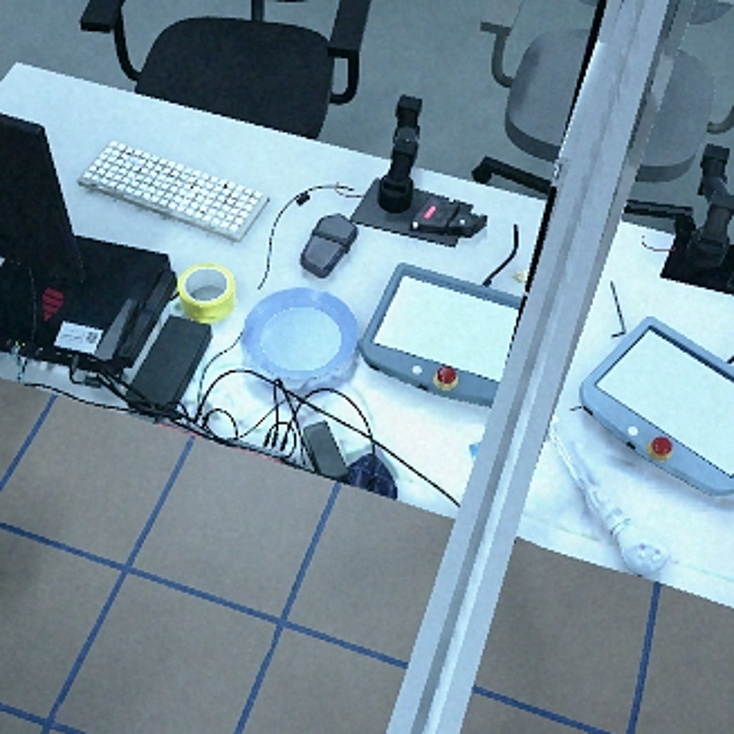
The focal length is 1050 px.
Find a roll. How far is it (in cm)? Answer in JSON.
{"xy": [200, 274], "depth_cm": 189.0}
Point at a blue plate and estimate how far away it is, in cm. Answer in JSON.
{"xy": [299, 326], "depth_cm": 186.1}
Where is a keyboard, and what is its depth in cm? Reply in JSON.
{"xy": [120, 167], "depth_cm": 206.4}
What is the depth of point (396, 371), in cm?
175.9
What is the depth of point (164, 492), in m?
1.59
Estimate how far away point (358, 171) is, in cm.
207.5
